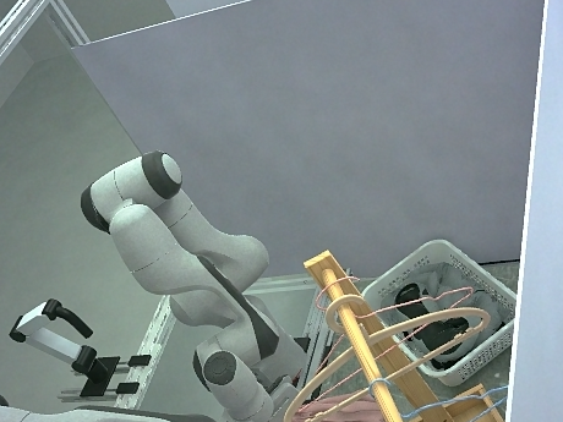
How far does the cream hanger at column 476, row 311 lie from the point of view of this shot?
(A) 5.4 m
(B) 2.9 m
(C) 1.5 m
(D) 10.1 m

C

How much distance separates the camera from the surface at column 83, row 394?
(A) 1.5 m
(B) 4.0 m
(C) 2.4 m
(D) 6.6 m

C

What is the depth value of the surface at column 475, row 389?
(A) 1.2 m
(B) 2.7 m
(C) 1.8 m
(D) 4.0 m

C

How far from the camera would you say the surface at column 479, row 116 is?
(A) 1.8 m
(B) 1.2 m
(C) 4.6 m
(D) 2.9 m

A

Depth reading at the surface at column 282, row 229?
(A) 1.3 m
(B) 2.3 m

B

Give me the depth of the surface at column 220, row 122.
(A) 2.1 m
(B) 1.5 m

A

